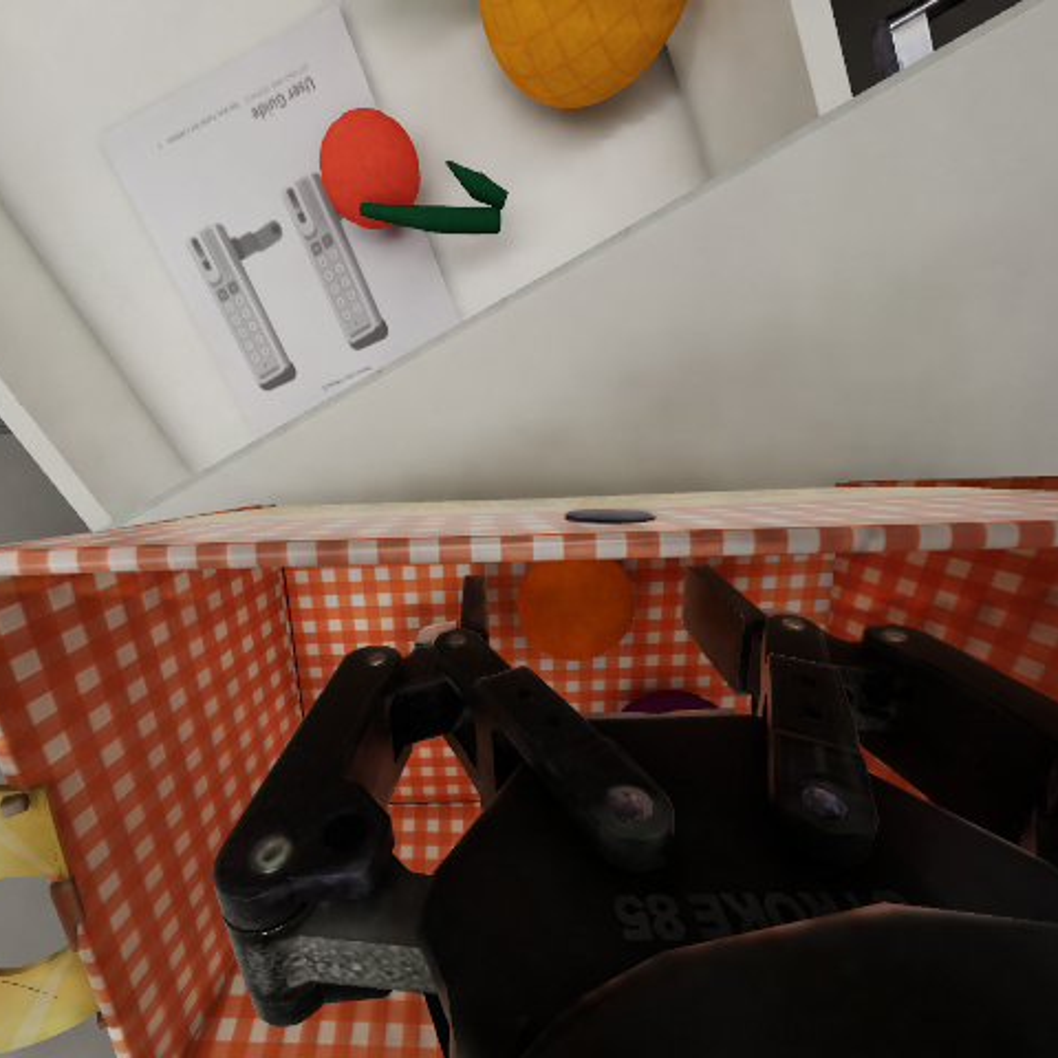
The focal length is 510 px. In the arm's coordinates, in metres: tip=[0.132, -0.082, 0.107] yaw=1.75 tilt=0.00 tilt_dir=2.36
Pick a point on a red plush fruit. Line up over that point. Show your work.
Red plush fruit: at (389, 173)
Spot straight below the gripper: (568, 567)
Offset right in the image ≈ -0.067 m
Offset up in the image ≈ 0.165 m
Image right, in the arm's axes = (cos(yaw), sin(yaw)) = (cos(1.75), sin(1.75)) = (-0.178, 0.984)
Image up, in the arm's axes = (-sin(yaw), cos(yaw)) = (-0.984, -0.178)
Move = offset right · image right + offset up · image up = -0.067 · (-0.178, 0.984) + 0.165 · (-0.984, -0.178) = (-0.150, -0.095) m
Goal = tip + move = (0.132, -0.082) + (-0.150, -0.095) = (-0.018, -0.177) m
Length of the move = √((-0.150)² + (-0.095)²) = 0.178 m
Lined up already (within 0.02 m)? 0.178 ≥ 0.02, so no
